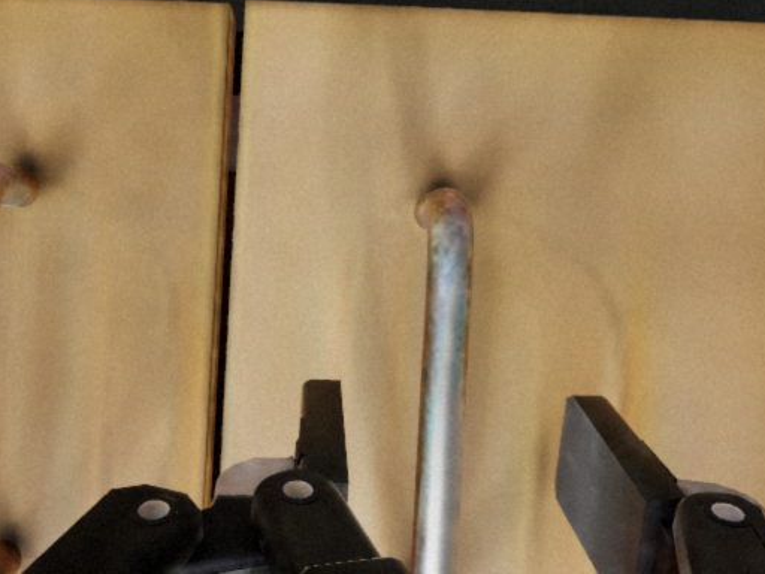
Side offset from my fingertips to the point at [522, 319] in mm? Answer: right: 29 millimeters
side-to-side offset of the point at [753, 217] from fingertips
Use mm. Answer: right: 87 millimeters
What's the approach distance from the fingertips to the point at [753, 217] in mm? Answer: 69 millimeters
what depth is the point at [522, 319] at
Use mm. Answer: 225 millimeters
Should the gripper go up or down in the onboard camera view so it's aimed squarely at the point at [753, 217]? Answer: up
